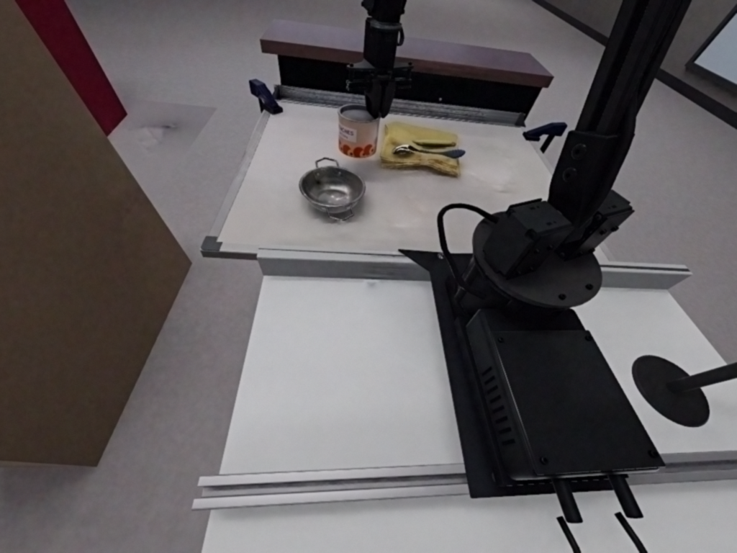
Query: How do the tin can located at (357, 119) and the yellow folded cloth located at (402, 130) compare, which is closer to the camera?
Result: The tin can.
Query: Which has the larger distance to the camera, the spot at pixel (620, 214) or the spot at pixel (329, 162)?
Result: The spot at pixel (329, 162).
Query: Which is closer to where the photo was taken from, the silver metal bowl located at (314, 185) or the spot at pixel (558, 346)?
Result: The spot at pixel (558, 346).
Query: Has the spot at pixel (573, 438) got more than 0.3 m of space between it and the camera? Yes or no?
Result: No.
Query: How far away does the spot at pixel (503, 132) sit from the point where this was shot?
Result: Approximately 0.65 m.
